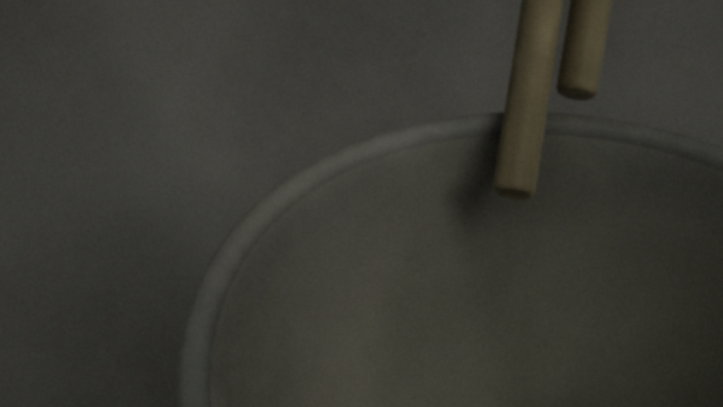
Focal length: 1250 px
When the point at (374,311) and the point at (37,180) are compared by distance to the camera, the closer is the point at (374,311).
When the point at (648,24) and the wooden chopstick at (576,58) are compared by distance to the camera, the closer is the wooden chopstick at (576,58).
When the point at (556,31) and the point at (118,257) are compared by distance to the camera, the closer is the point at (556,31).
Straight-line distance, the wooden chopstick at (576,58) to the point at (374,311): 1.8 inches.
